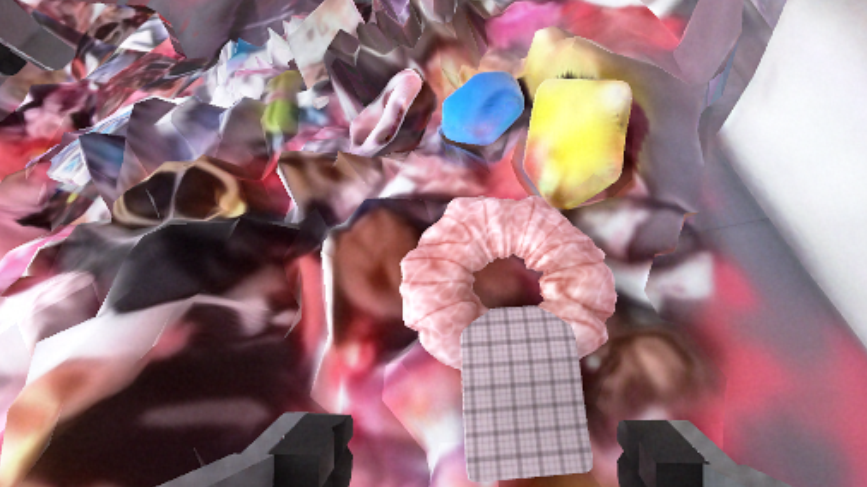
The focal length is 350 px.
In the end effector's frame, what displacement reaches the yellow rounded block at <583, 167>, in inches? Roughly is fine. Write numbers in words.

Right by two inches, up by three inches, forward by three inches

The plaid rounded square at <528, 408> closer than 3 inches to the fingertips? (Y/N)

Y

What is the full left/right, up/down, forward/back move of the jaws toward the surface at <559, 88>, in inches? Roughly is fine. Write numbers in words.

Right by one inch, up by five inches, forward by three inches

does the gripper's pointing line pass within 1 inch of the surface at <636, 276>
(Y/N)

N

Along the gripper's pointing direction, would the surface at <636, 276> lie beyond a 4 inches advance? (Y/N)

N

